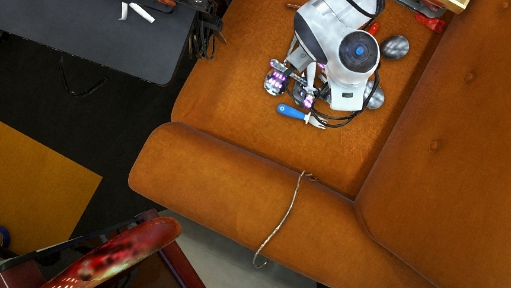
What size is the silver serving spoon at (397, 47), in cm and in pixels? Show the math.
Physical span ≈ 7.8 cm
Edges: (379, 47), (409, 47)
Apparent span = 409 - 379 = 30 px
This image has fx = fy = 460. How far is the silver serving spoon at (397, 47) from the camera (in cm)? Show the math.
Depth = focal length × physical span / apparent span = 460 × 7.8 / 30 = 119.6 cm
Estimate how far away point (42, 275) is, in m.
0.293
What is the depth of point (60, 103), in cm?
165.6
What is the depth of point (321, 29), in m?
0.792
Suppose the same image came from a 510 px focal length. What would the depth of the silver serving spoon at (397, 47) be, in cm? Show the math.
Depth = focal length × physical span / apparent span = 510 × 7.8 / 30 = 132.6 cm
